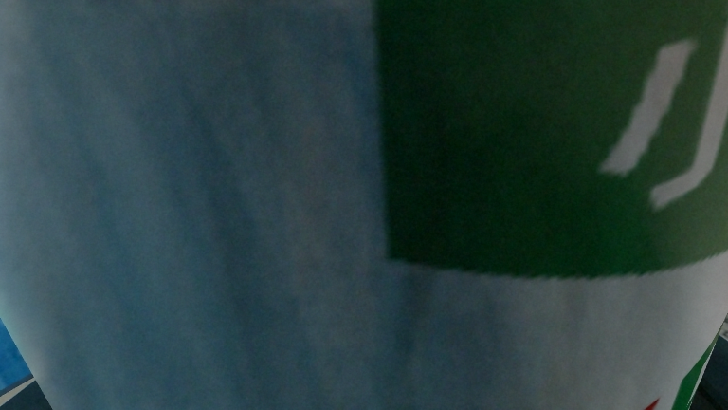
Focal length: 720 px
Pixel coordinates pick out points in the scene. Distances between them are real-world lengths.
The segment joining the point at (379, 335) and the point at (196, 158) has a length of 1.1 centimetres.
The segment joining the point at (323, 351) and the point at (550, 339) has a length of 1.0 centimetres.
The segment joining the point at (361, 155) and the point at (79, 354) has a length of 2.1 centimetres.
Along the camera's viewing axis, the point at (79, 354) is 3.6 centimetres out.
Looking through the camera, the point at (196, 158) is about 2.4 centimetres away.
